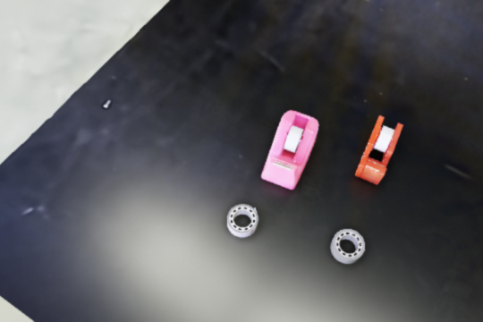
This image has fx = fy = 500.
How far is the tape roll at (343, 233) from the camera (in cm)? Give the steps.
True size ≈ 4.4 cm
Edge pixels: (335, 258), (359, 234)
Size in pixels = √((359 − 335)² + (258 − 234)²) = 34 px
Distance = focal length × true size / size in pixels = 500 × 4.4 / 34 = 64.7 cm
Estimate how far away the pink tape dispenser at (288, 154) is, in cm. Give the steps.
True size ≈ 10.5 cm
Edge pixels: (277, 184), (303, 114)
Size in pixels = √((303 − 277)² + (184 − 114)²) = 75 px
Distance = focal length × true size / size in pixels = 500 × 10.5 / 75 = 70.0 cm
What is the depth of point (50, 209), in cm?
66.3
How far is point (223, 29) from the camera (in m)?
0.828
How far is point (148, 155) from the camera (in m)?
0.711
